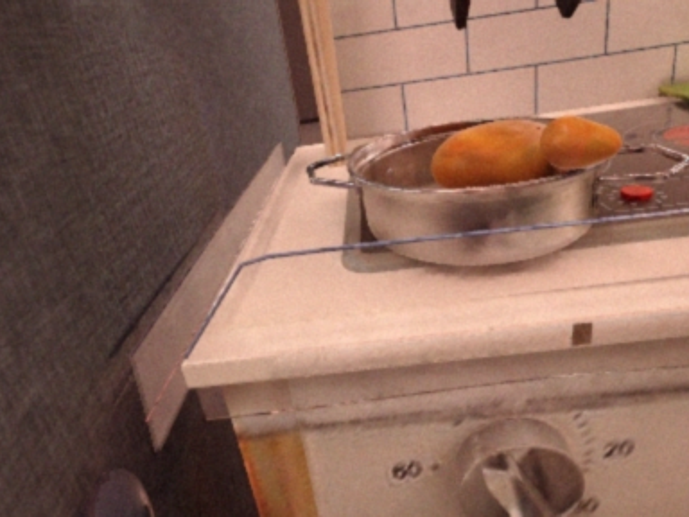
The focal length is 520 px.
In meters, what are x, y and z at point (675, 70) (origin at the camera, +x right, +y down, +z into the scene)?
(0.243, -0.137, 0.380)

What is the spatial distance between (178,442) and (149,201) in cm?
15.3

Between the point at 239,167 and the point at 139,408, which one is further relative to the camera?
the point at 239,167

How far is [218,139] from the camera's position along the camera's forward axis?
490mm

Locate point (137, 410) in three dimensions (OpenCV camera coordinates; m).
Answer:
(-0.113, 0.082, 0.287)

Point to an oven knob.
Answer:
(514, 460)

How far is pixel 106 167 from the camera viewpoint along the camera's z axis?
286mm

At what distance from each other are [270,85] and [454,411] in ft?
2.246

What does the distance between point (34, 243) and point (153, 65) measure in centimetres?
19.1

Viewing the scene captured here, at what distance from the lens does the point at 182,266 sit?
0.371 m

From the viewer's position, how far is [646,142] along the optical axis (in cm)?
27.9

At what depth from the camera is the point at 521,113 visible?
0.397 meters

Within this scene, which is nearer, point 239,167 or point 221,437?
point 221,437

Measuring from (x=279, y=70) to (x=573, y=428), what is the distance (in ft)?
2.619

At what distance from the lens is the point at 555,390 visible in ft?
0.569

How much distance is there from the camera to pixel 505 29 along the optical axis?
0.373 metres

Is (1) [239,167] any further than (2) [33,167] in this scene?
Yes

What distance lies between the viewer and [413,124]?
1.323 ft
